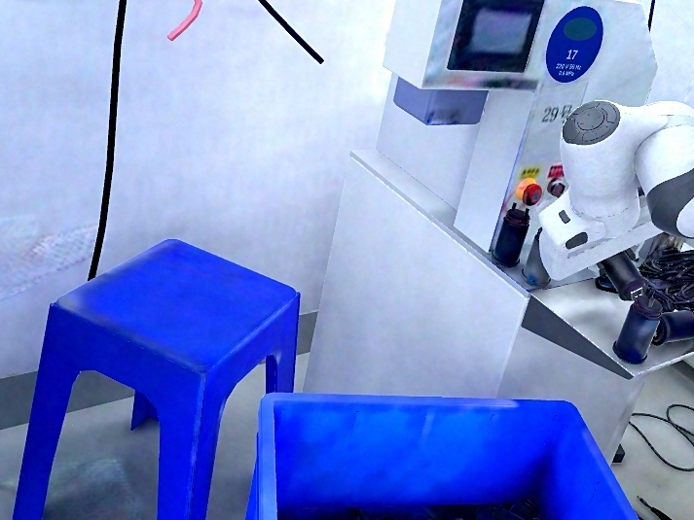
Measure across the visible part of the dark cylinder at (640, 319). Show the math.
Actual size ≈ 10.2 cm
Opposite edges: (625, 362), (652, 289)
Size in the image = √((652 - 625)² + (362 - 289)²) = 78 px
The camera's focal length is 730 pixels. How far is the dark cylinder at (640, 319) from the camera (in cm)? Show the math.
Distance from the camera = focal length × actual size / size in the image = 730 × 10.2 / 78 = 95.5 cm
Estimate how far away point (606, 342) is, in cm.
99.6
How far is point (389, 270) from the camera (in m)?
1.34
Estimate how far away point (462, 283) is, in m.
1.19
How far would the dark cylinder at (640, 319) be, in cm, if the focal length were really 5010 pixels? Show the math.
Distance from the camera = focal length × actual size / size in the image = 5010 × 10.2 / 78 = 655.2 cm
